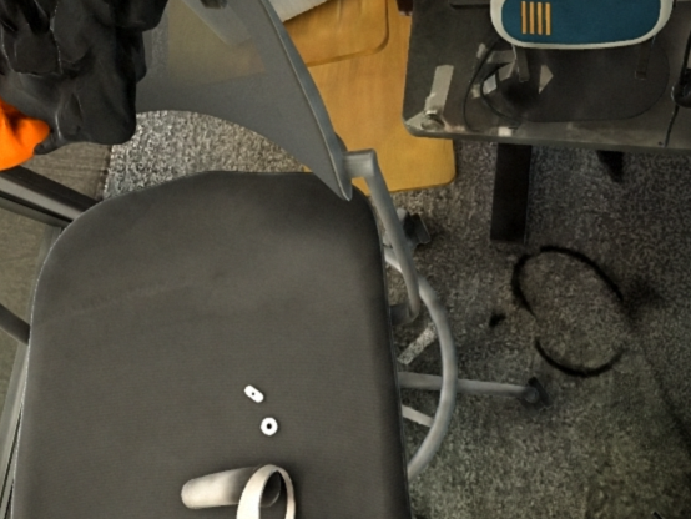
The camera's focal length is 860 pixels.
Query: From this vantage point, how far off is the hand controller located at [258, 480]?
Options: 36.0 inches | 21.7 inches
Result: 36.0 inches
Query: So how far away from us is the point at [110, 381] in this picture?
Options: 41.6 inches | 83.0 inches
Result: 41.6 inches
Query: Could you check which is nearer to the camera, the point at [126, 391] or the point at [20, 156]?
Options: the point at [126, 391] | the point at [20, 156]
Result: the point at [20, 156]
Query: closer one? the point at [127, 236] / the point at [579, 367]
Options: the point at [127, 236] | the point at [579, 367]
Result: the point at [127, 236]
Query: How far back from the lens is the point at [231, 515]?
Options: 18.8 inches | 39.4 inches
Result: 39.4 inches
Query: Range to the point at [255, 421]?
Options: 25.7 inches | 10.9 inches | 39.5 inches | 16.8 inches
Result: 39.5 inches
